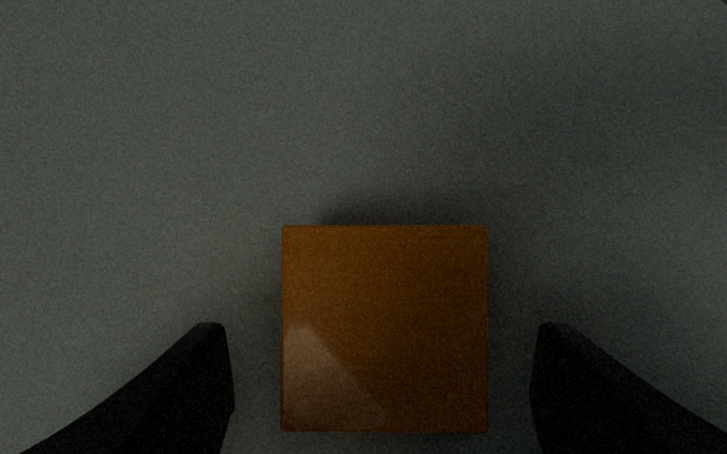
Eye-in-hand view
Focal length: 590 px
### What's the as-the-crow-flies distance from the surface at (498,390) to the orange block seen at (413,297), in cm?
5.3

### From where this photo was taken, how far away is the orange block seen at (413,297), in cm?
11.1

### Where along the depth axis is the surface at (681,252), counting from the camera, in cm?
14.9

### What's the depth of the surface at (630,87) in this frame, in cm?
15.2

